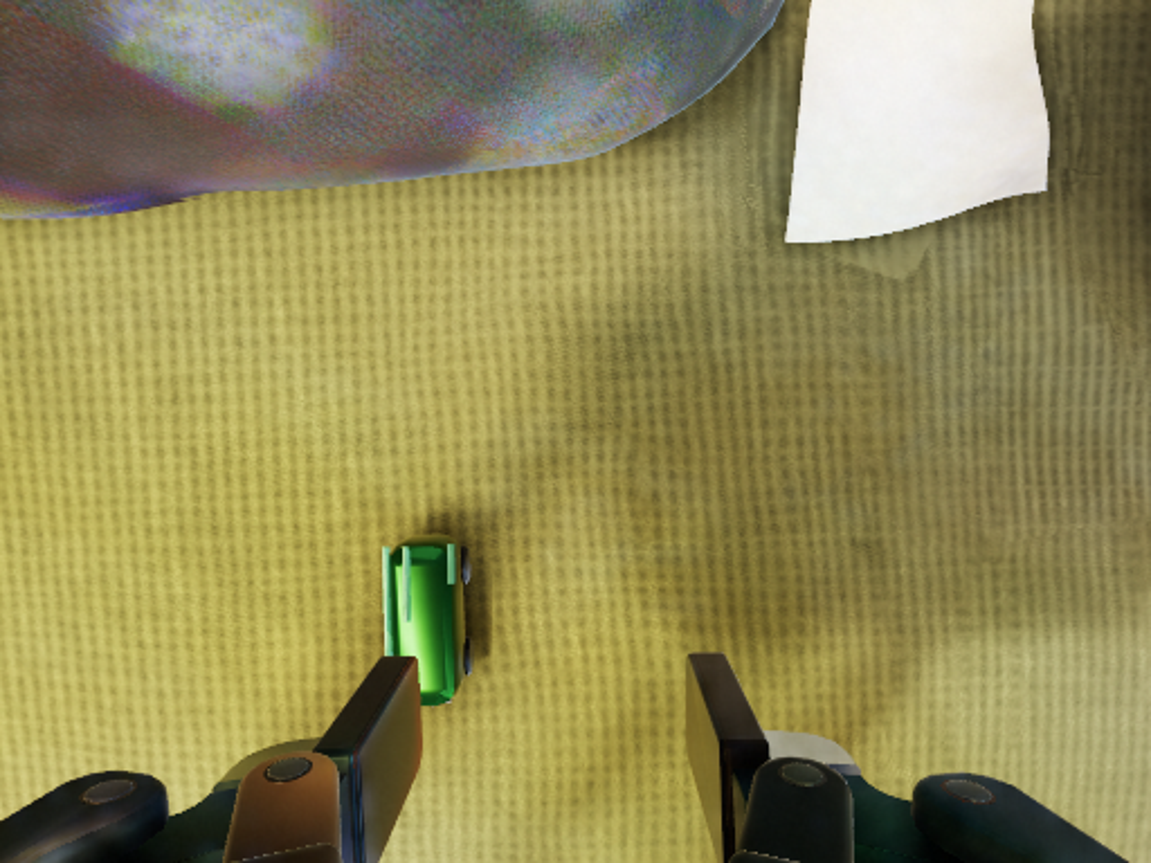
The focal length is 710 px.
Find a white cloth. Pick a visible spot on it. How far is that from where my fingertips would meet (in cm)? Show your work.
Where the fingertips would meet: pixel (555, 705), depth ≈ 13.7 cm
White cloth: pixel (891, 129), depth ≈ 25.8 cm
Forward = object depth - fingertip depth = 25.8 - 13.7 = 12.1 cm
Right of the fingertips ≈ 11.9 cm
Down from the fingertips ≈ -16.3 cm
Total distance = sqrt(forward^2 + right^2 + down^2) = sqrt(12.1^2 + 11.9^2 + (-16.3)^2) = 23.5 cm
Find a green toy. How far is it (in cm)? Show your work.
Pixel: (426, 634)
Edge pixels: (425, 534), (431, 705)
Size in the image = sqrt((431 - 425)^2 + (705 - 534)^2) = 171 px
True size ≈ 5.8 cm
Distance = focal length * true size / size in the image = 710 * 5.8 / 171 = 24.1 cm
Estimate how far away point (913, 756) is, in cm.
27.2
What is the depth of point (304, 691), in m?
0.270
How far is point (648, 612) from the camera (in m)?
0.270
